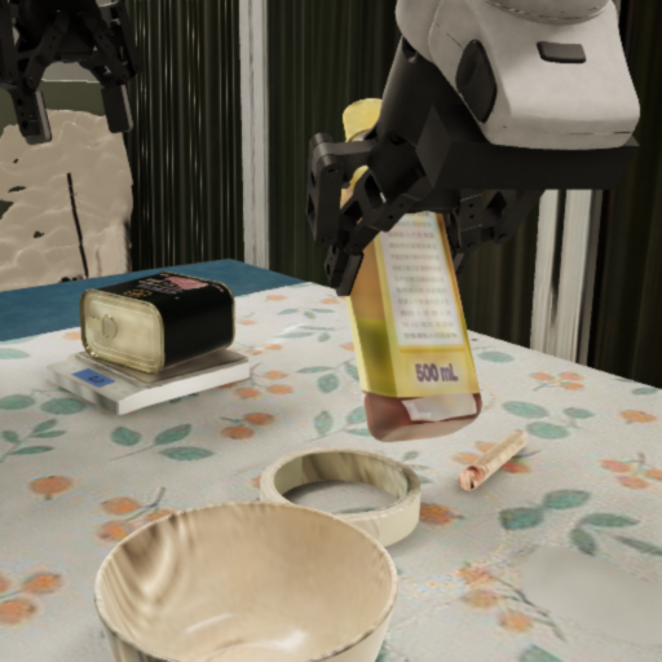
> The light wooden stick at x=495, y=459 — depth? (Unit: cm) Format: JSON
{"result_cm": 55.7}
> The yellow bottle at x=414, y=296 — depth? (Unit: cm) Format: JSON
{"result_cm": 48.4}
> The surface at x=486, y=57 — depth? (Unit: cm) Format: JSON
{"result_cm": 34.3}
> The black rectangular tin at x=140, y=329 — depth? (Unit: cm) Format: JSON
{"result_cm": 66.7}
